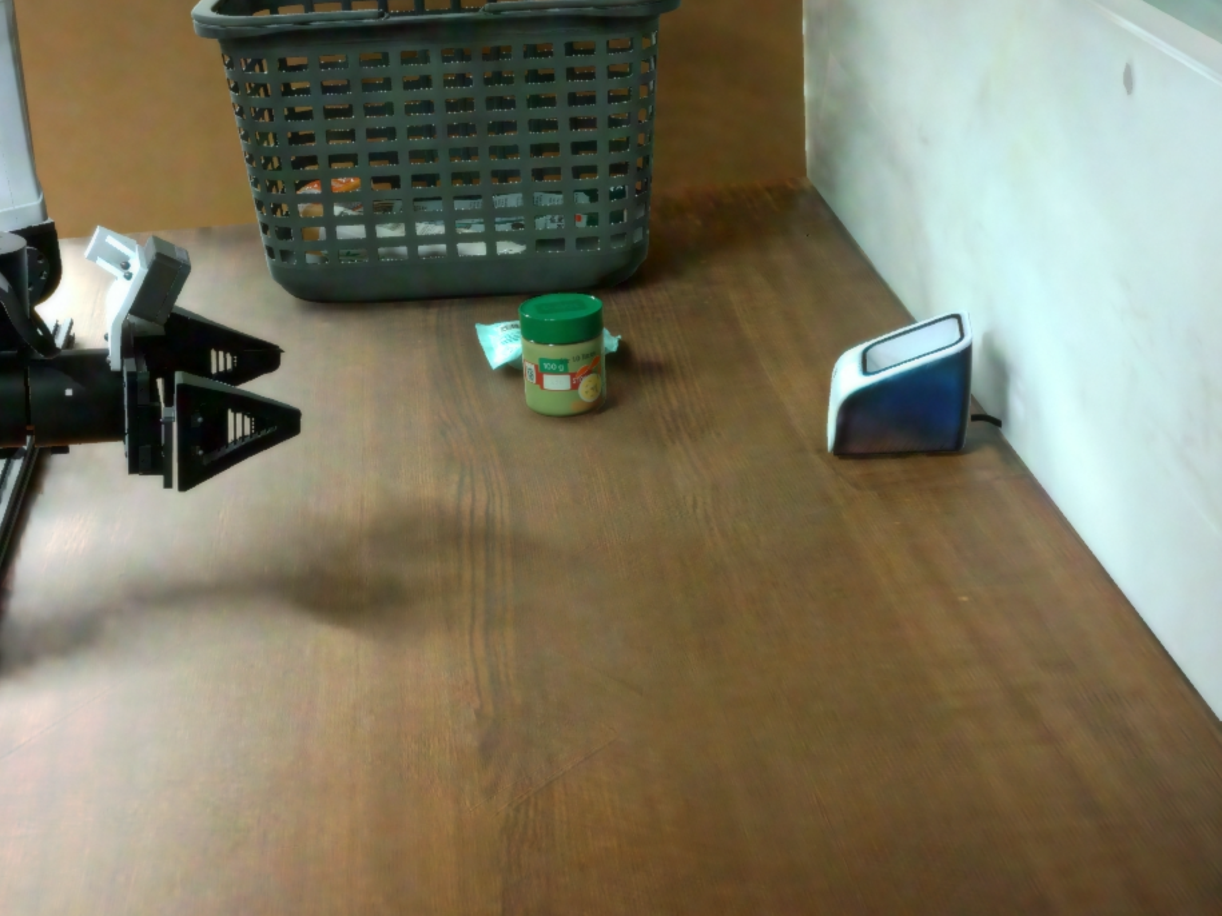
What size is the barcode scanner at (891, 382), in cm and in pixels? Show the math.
True size ≈ 10.8 cm
Edges: (831, 384), (972, 381)
Apparent size = sqrt((972 - 831)^2 + (384 - 381)^2) = 141 px
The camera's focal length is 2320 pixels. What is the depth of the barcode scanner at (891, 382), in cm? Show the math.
Distance from the camera = focal length * true size / apparent size = 2320 * 10.8 / 141 = 177.7 cm
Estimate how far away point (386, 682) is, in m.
1.429
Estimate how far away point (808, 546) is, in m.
1.582
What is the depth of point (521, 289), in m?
2.121
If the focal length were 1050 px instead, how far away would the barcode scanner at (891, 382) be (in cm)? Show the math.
Distance from the camera = focal length * true size / apparent size = 1050 * 10.8 / 141 = 80.4 cm
